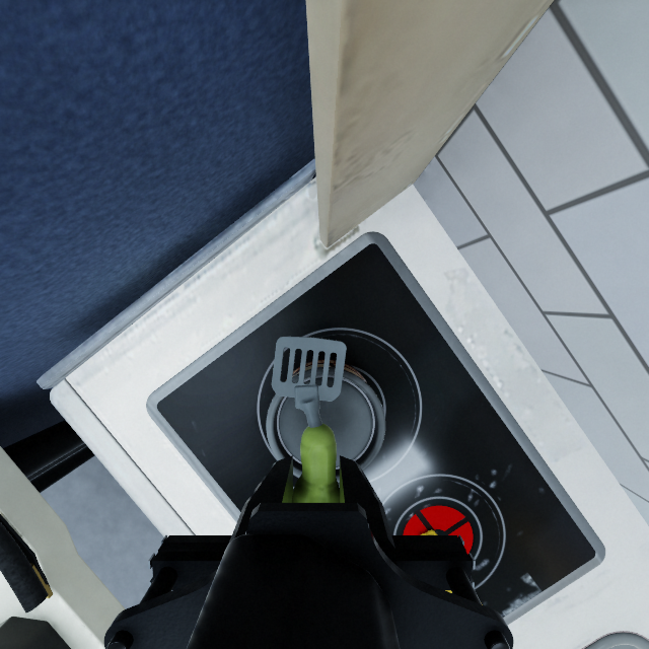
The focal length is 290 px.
Relative to the camera, the spatula @ (320, 477) sits at a depth of 5.1 inches.
From the viewpoint of this photo, point (247, 297) is 7.6 inches away.
The z-distance from the camera to point (583, 51) is 2.9 inches.
The estimated depth of point (640, 95) from the camera is 2.7 inches.
Point (271, 29) sits 4.4 inches from the camera.
